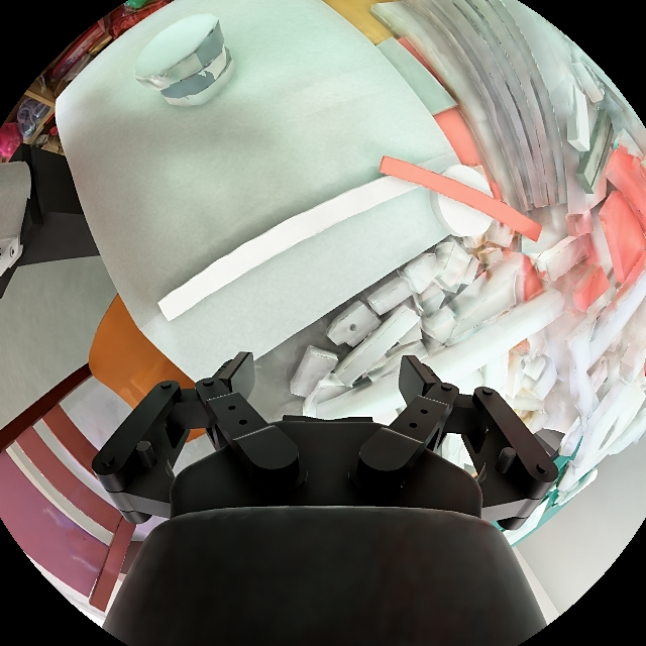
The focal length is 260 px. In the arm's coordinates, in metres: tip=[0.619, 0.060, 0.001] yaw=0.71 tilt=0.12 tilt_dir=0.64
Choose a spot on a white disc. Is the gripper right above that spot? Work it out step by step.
White disc: at (190, 63)
Going straight down, the gripper lands at: (314, 321)
Gap right in the image ≈ -0.110 m
Gap up in the image ≈ 0.233 m
Image right, in the arm's axes = (cos(yaw), sin(yaw)) = (cos(0.71), sin(0.71)) = (0.758, 0.652)
Image up, in the arm's axes = (-sin(yaw), cos(yaw)) = (-0.652, 0.758)
Move = gap right · image right + gap up · image up = -0.110 · (0.758, 0.652) + 0.233 · (-0.652, 0.758) = (-0.235, 0.105) m
Target = tip + move = (0.619, 0.060) + (-0.235, 0.105) = (0.384, 0.165) m
Length of the move = √((-0.235)² + 0.105²) = 0.257 m
Lined up (within 0.02 m)? 0.257 ≥ 0.02, so no
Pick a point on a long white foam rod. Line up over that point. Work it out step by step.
Long white foam rod: at (457, 356)
Going straight down, the gripper lands at: (314, 321)
Gap right in the image ≈ 0.129 m
Gap up in the image ≈ -0.023 m
Image right, in the arm's axes = (cos(yaw), sin(yaw)) = (cos(0.71), sin(0.71)) = (0.758, 0.652)
Image up, in the arm's axes = (-sin(yaw), cos(yaw)) = (-0.652, 0.758)
Move = gap right · image right + gap up · image up = 0.129 · (0.758, 0.652) + (-0.023) · (-0.652, 0.758) = (0.113, 0.067) m
Target = tip + move = (0.619, 0.060) + (0.113, 0.067) = (0.732, 0.127) m
Length of the move = √(0.113² + 0.067²) = 0.131 m
Lined up before moving (within 0.02 m)? 0.131 ≥ 0.02, so no
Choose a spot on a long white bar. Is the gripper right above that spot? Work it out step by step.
Long white bar: at (318, 216)
Going straight down, the gripper lands at: (314, 321)
Gap right in the image ≈ 0.000 m
Gap up in the image ≈ 0.095 m
Image right, in the arm's axes = (cos(yaw), sin(yaw)) = (cos(0.71), sin(0.71)) = (0.758, 0.652)
Image up, in the arm's axes = (-sin(yaw), cos(yaw)) = (-0.652, 0.758)
Move = gap right · image right + gap up · image up = 0.000 · (0.758, 0.652) + 0.095 · (-0.652, 0.758) = (-0.062, 0.072) m
Target = tip + move = (0.619, 0.060) + (-0.062, 0.072) = (0.557, 0.132) m
Length of the move = √((-0.062)² + 0.072²) = 0.095 m
Lined up (within 0.02 m)? 0.095 ≥ 0.02, so no
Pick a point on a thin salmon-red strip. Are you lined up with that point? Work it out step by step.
Thin salmon-red strip: at (413, 171)
Going straight down, the gripper lands at: (314, 321)
Gap right in the image ≈ 0.080 m
Gap up in the image ≈ 0.141 m
Image right, in the arm's axes = (cos(yaw), sin(yaw)) = (cos(0.71), sin(0.71)) = (0.758, 0.652)
Image up, in the arm's axes = (-sin(yaw), cos(yaw)) = (-0.652, 0.758)
Move = gap right · image right + gap up · image up = 0.080 · (0.758, 0.652) + 0.141 · (-0.652, 0.758) = (-0.031, 0.159) m
Target = tip + move = (0.619, 0.060) + (-0.031, 0.159) = (0.588, 0.219) m
Length of the move = √((-0.031)² + 0.159²) = 0.162 m
Lined up (within 0.02 m)? 0.162 ≥ 0.02, so no
